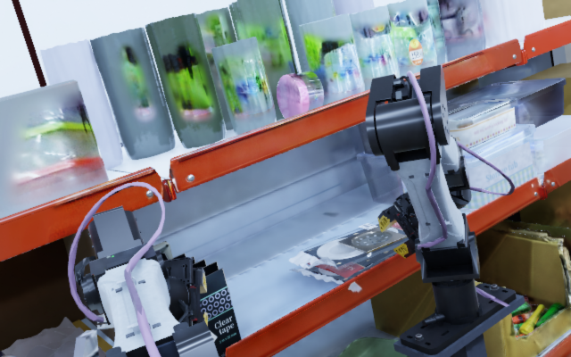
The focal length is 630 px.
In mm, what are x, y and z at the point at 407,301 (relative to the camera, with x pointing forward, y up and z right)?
(1508, -295, 292)

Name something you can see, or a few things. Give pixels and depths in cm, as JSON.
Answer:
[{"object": "drain cover", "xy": [351, 244], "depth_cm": 122.2}]

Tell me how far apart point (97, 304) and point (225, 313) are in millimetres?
384

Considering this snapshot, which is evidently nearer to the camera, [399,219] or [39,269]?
[399,219]

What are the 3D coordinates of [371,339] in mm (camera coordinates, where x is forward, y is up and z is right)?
(1470, -377, 202)

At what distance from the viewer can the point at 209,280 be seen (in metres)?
0.991

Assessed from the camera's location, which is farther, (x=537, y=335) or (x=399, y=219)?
(x=537, y=335)

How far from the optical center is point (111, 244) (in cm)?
71.3

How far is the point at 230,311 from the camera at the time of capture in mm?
1020

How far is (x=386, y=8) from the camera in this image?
1199mm

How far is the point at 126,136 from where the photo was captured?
1157 mm

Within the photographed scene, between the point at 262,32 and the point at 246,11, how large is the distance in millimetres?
48

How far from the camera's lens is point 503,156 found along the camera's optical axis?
1.410m

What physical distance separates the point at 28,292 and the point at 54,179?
438 millimetres

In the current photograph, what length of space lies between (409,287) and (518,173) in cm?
36.5

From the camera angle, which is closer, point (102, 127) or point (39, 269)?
point (102, 127)

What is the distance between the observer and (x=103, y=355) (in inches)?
44.13

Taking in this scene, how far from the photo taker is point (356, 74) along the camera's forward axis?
115.1cm
